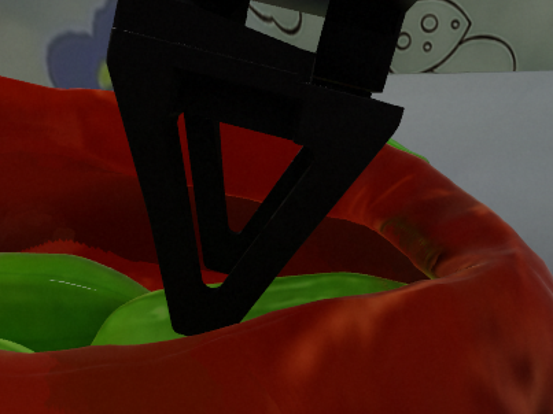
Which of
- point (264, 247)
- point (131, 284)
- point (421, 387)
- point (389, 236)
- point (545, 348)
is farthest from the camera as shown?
point (131, 284)

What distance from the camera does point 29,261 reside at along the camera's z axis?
0.781 feet

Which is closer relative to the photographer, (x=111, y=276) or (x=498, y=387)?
(x=498, y=387)

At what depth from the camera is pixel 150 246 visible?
33.9 cm

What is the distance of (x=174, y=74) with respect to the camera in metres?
0.147

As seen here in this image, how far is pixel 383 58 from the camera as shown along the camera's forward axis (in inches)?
6.94

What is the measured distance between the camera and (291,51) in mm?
143

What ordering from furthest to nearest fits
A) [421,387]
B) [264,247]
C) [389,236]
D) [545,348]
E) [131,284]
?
[131,284]
[389,236]
[264,247]
[545,348]
[421,387]

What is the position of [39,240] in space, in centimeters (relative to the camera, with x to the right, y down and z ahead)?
(-12.2, 1.7, 33.4)

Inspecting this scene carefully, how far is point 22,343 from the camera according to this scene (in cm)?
21.8

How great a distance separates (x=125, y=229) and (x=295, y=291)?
0.572 feet

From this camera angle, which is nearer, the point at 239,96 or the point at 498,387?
the point at 498,387

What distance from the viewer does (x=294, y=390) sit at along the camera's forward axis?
10.7 centimetres

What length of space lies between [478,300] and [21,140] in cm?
23.0

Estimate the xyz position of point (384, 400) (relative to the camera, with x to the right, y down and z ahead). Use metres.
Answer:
(0.019, 0.033, 0.113)

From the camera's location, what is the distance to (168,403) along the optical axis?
9.9 centimetres

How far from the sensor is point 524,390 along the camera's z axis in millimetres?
135

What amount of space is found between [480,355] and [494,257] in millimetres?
28

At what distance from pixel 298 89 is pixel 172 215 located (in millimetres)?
46

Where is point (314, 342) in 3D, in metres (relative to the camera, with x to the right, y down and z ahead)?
(0.006, 0.022, 0.109)

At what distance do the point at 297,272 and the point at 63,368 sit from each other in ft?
0.663

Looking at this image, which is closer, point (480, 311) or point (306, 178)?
point (480, 311)

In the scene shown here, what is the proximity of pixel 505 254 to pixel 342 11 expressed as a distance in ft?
0.248
